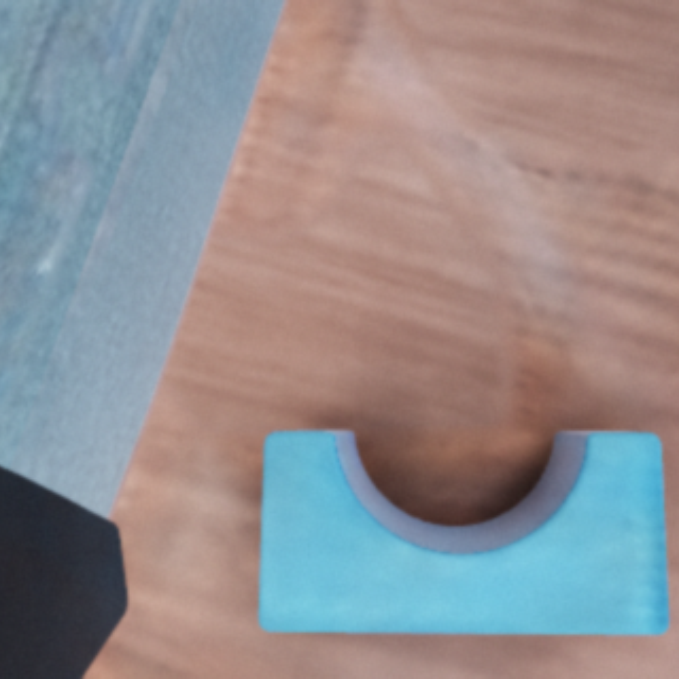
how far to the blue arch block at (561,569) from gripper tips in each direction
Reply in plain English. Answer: Measured from the fingertips in the gripper frame, the blue arch block lies 2.0 centimetres right, 1.3 centimetres down and 1.7 centimetres forward.
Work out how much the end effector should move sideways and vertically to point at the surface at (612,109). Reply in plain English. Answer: Aiming the tool tip at the surface at (612,109) without moving forward requires 4.0 centimetres right and 5.8 centimetres up.
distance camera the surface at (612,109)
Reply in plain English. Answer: From the viewpoint of this photo, the surface at (612,109) is 14.0 centimetres away.
